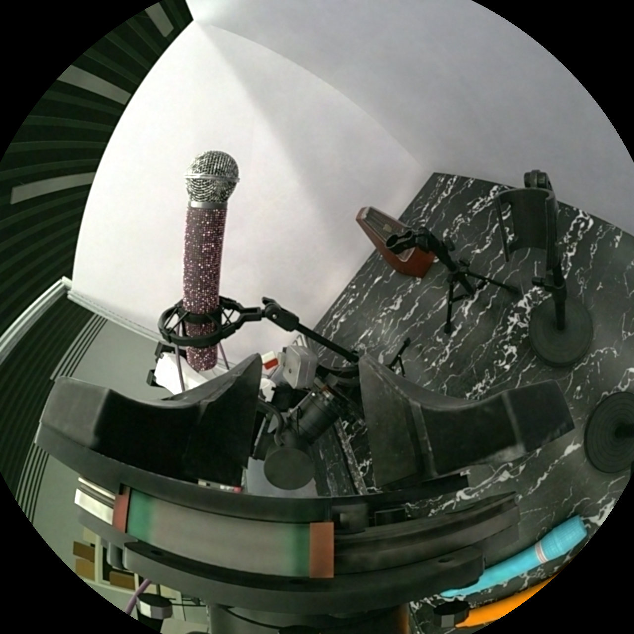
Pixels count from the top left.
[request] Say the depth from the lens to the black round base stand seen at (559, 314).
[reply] 7.8in.
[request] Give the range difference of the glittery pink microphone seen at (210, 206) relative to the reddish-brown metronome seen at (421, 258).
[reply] -13.0in.
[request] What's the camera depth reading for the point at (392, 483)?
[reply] 3.3in.
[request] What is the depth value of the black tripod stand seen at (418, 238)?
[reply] 11.6in.
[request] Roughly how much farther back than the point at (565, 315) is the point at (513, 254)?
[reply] 4.9in.
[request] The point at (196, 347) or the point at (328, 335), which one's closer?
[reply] The point at (196, 347).
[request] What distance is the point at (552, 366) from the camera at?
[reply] 9.1in.
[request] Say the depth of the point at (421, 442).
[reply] 2.5in.
